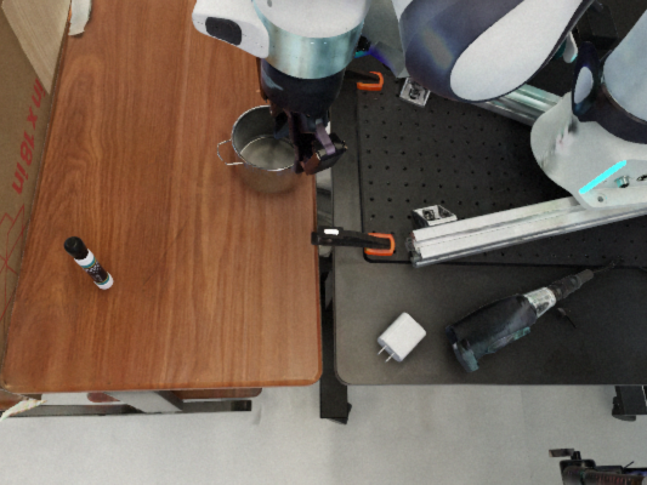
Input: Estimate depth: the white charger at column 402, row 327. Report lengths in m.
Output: 0.638
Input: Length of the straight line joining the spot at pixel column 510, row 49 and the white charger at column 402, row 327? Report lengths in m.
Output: 0.404
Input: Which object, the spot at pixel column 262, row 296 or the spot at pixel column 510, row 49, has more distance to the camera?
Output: spot at pixel column 262, row 296
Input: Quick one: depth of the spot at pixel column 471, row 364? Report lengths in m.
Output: 0.613
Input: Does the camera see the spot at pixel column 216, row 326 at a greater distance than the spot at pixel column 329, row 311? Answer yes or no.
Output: no
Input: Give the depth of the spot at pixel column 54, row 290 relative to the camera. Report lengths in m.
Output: 0.609
